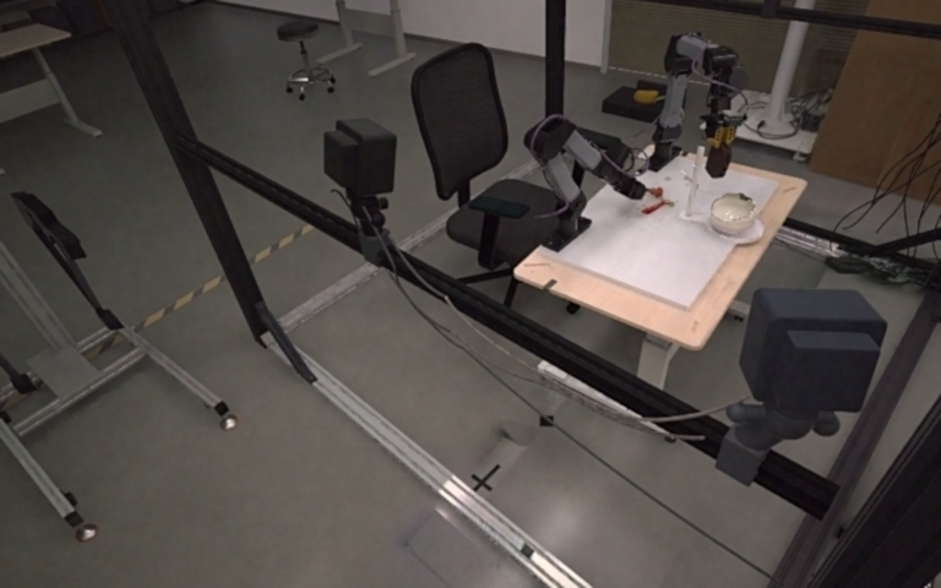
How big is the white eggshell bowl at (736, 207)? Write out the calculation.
Physical size ≈ 13.6 cm
Opposite edges: (713, 223), (754, 202)
Size in the image = √((754 − 713)² + (223 − 202)²) = 46 px
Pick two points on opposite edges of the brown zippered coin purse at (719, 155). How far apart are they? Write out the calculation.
Physical size ≈ 11.2 cm
Opposite edges: (712, 178), (724, 142)
Size in the image = √((724 − 712)² + (178 − 142)²) = 38 px
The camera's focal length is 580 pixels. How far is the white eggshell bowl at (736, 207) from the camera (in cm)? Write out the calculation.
Distance from the camera = focal length × physical size / size in the image = 580 × 13.6 / 46 = 171.5 cm
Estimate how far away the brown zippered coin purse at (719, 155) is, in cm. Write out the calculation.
Distance from the camera = focal length × physical size / size in the image = 580 × 11.2 / 38 = 170.9 cm
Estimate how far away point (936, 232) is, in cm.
237.1
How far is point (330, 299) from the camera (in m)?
2.695
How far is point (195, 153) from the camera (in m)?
1.834
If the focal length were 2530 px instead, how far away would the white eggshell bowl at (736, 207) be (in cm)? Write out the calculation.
Distance from the camera = focal length × physical size / size in the image = 2530 × 13.6 / 46 = 748.0 cm
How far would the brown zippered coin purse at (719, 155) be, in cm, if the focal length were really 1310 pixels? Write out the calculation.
Distance from the camera = focal length × physical size / size in the image = 1310 × 11.2 / 38 = 386.1 cm
